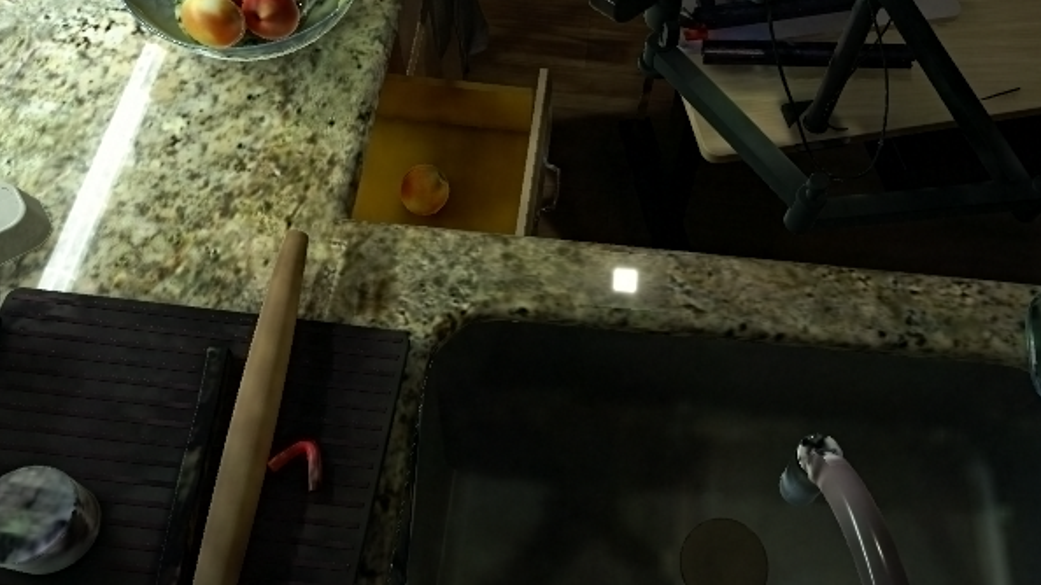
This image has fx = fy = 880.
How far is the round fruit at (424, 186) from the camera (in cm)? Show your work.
Real size ≈ 6.8 cm
Opposite edges: (424, 164), (424, 215)
Apparent size = 215 - 164 = 51 px
Depth = focal length × real size / apparent size = 880 × 6.8 / 51 = 117.3 cm
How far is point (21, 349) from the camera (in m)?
0.892
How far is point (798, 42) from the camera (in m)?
1.236
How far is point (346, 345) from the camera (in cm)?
92.9
